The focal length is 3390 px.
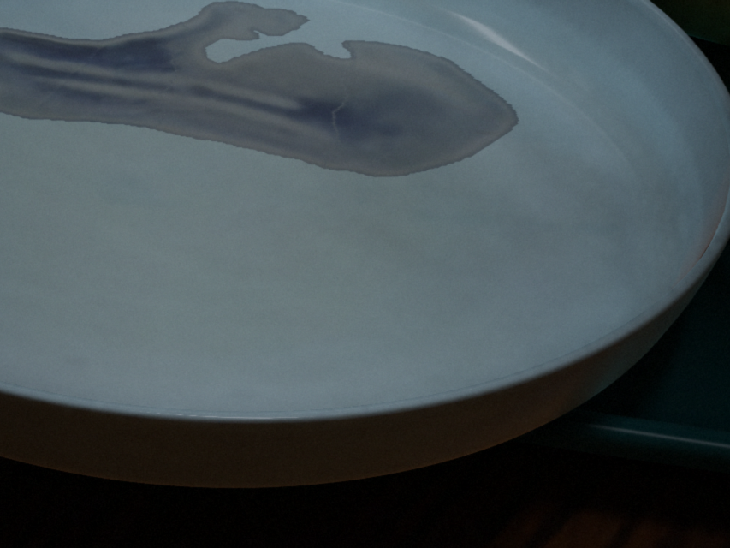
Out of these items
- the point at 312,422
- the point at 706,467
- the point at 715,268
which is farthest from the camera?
the point at 715,268

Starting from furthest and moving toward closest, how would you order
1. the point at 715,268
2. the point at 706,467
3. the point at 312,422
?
the point at 715,268 → the point at 706,467 → the point at 312,422

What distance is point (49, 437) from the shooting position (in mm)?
505

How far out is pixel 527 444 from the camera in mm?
568

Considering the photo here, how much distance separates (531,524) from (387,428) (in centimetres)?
5.6

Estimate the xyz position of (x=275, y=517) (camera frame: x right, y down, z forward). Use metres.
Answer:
(-0.014, 0.040, 0.551)

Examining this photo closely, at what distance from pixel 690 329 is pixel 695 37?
0.08 metres

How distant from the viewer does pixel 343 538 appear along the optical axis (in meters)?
0.55

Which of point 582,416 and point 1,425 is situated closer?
point 1,425

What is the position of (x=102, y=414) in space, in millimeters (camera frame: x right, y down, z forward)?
(-39, 21, 498)

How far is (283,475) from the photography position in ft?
1.68

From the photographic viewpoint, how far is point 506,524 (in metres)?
0.55

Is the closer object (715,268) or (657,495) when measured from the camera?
(657,495)

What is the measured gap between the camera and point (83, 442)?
504 millimetres

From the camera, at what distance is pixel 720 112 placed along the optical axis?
1.930 feet

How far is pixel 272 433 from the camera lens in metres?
0.50

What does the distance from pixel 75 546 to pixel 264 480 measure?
0.151 ft

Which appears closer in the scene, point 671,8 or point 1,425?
point 1,425

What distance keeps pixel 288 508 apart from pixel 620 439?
55 millimetres

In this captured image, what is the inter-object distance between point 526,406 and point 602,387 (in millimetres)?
23

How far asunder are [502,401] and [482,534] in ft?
0.14

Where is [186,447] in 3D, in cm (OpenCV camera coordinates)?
(-2.6, 2.6, 50.3)

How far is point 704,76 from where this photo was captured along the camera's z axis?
597 mm
